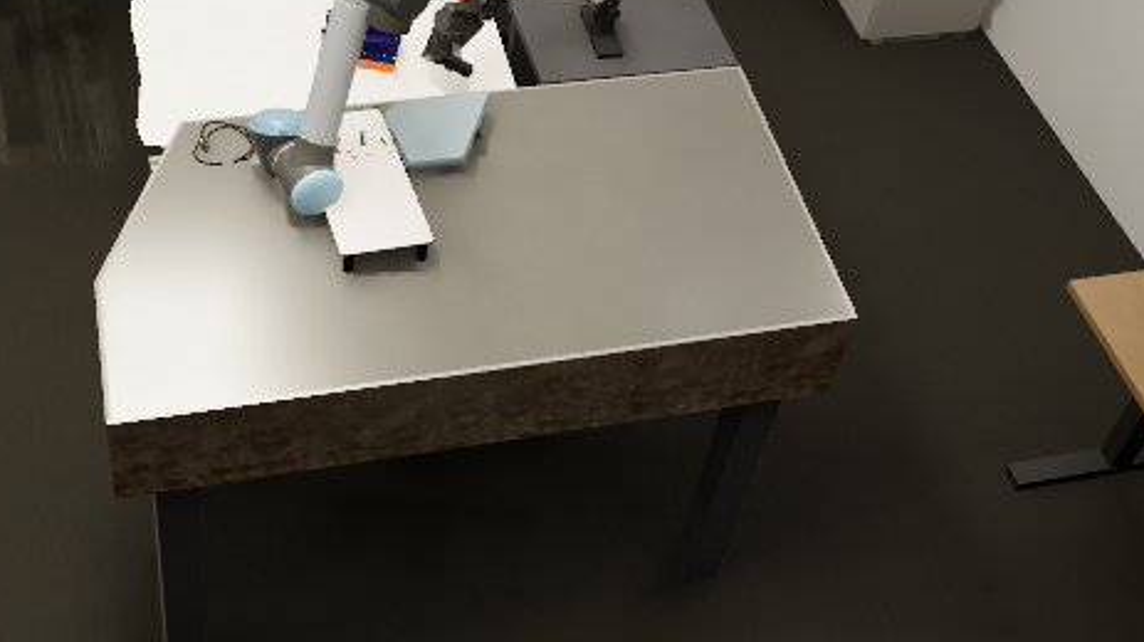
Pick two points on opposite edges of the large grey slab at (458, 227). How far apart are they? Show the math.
Real span ~ 151.0 cm
Edges: (96, 279), (792, 181)
Span in the image = sqrt((792 - 96)**2 + (279 - 181)**2) = 703 px
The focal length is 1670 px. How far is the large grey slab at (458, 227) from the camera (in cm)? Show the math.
Distance from the camera = focal length * real span / span in the image = 1670 * 151.0 / 703 = 358.7 cm
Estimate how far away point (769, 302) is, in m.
3.487
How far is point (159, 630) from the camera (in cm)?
396.0
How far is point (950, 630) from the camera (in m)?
4.248
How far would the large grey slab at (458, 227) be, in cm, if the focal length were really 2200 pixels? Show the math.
Distance from the camera = focal length * real span / span in the image = 2200 * 151.0 / 703 = 472.5 cm
